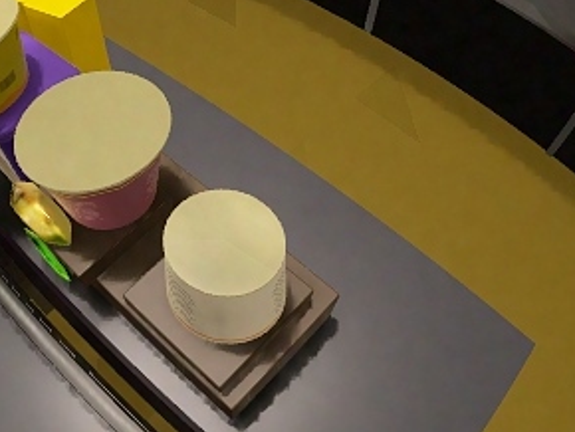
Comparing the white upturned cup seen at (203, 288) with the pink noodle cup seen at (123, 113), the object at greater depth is the pink noodle cup.
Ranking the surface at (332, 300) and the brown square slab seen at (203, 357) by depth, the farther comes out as the surface at (332, 300).
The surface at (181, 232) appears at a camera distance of 419 mm.
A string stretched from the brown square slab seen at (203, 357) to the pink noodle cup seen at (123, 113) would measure 247 mm.
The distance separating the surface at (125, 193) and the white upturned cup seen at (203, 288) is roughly 133 mm.
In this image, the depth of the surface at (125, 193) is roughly 458 mm.
